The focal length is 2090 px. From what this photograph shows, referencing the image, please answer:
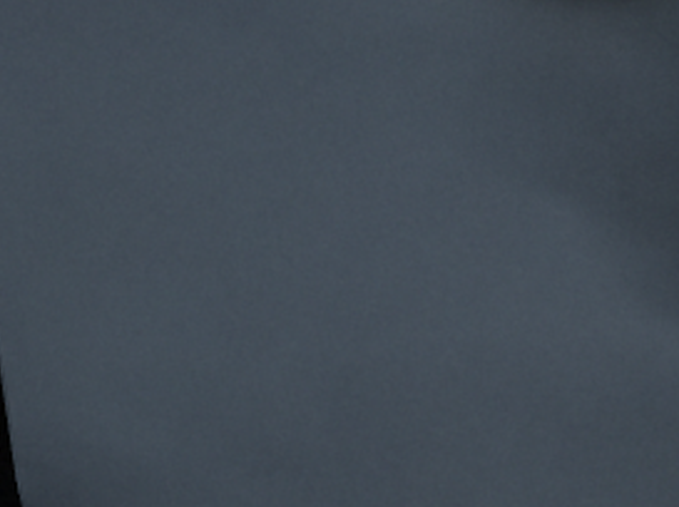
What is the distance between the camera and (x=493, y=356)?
763 millimetres

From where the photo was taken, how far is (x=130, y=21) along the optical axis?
2.937 ft

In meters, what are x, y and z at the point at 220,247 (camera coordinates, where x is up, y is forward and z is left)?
(0.002, 0.817, 0.047)

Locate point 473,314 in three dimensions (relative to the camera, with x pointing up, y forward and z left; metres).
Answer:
(-0.022, 0.775, -0.050)

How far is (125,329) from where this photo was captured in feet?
2.639

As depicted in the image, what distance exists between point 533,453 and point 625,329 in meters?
0.059

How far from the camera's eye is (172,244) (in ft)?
2.698

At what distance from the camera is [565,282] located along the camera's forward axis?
0.775 m

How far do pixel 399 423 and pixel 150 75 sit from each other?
0.207 meters

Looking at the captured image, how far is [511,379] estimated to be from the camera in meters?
0.756

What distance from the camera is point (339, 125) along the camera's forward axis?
83.9 cm

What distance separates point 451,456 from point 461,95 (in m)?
0.163

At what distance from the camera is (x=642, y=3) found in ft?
2.759

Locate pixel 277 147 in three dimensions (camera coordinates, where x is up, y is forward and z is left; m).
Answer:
(0.043, 0.839, 0.025)

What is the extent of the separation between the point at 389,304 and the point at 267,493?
0.087 m

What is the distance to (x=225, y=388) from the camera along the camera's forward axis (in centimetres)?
77.9
